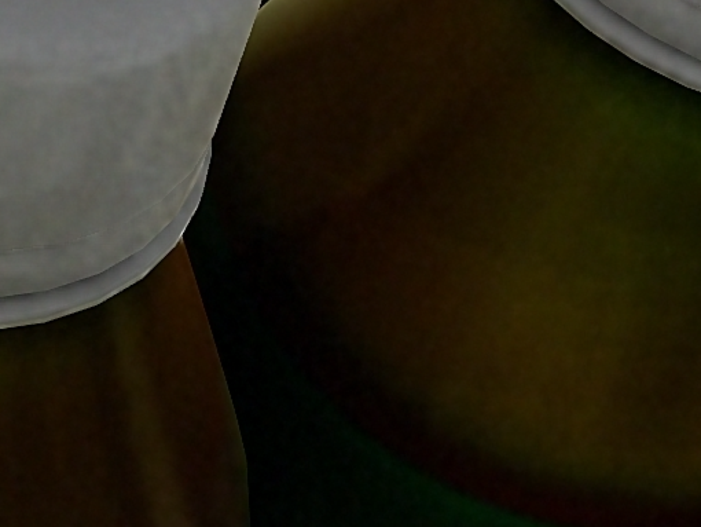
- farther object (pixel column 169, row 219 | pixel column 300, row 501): pixel column 300, row 501
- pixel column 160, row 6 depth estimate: 179 mm
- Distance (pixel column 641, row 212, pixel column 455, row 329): 15 mm
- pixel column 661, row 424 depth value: 231 mm
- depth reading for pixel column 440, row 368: 231 mm
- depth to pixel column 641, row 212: 227 mm
